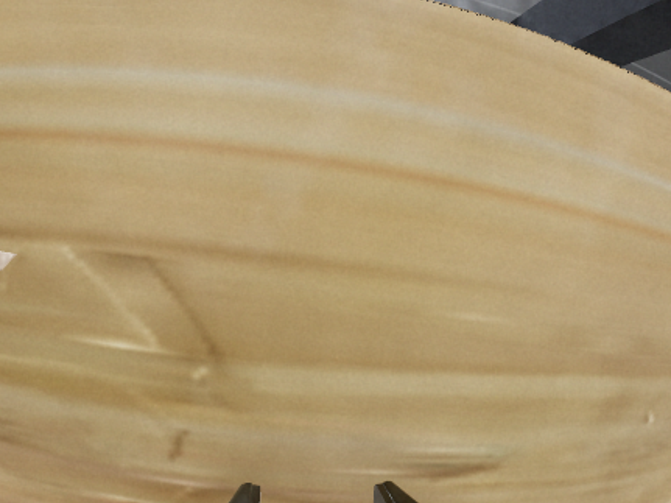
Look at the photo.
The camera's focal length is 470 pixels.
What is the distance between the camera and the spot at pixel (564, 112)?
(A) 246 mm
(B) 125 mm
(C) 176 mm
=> B
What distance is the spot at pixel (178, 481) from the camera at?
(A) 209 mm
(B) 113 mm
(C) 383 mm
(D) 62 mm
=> B
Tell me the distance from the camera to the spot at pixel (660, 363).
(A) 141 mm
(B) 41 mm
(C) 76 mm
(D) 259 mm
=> A
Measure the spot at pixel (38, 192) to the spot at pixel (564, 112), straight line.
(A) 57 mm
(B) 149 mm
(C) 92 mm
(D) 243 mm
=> B
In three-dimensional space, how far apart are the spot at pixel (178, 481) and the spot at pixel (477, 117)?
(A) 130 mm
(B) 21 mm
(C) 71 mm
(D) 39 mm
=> A
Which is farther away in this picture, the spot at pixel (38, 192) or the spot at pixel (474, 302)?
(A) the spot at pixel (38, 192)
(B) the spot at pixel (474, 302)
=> B
